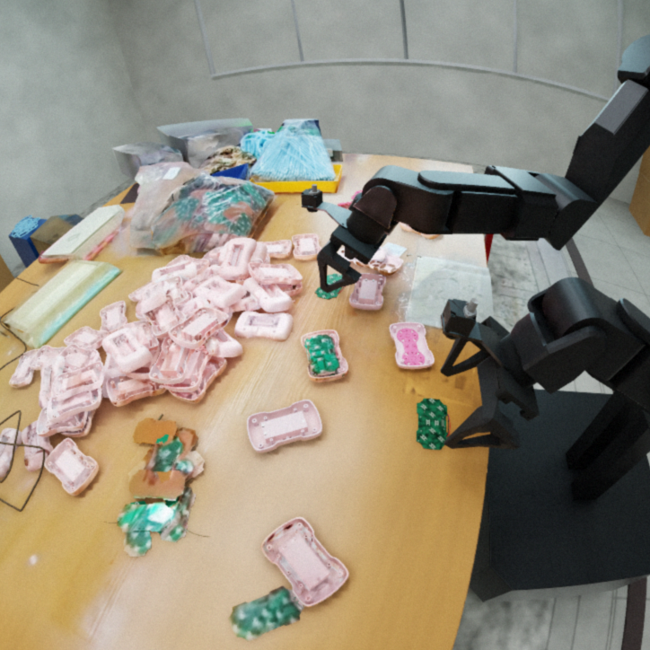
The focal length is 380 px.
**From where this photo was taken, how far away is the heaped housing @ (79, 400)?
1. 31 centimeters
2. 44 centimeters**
2.

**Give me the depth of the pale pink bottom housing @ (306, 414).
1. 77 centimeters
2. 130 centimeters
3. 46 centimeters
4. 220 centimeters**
3.

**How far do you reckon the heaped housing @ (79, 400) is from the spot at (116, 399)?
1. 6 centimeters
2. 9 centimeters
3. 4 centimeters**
1.

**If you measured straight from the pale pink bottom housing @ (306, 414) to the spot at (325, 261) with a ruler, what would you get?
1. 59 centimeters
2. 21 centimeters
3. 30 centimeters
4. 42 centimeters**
2.

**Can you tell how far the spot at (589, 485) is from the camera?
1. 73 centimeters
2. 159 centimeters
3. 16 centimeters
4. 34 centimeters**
1.

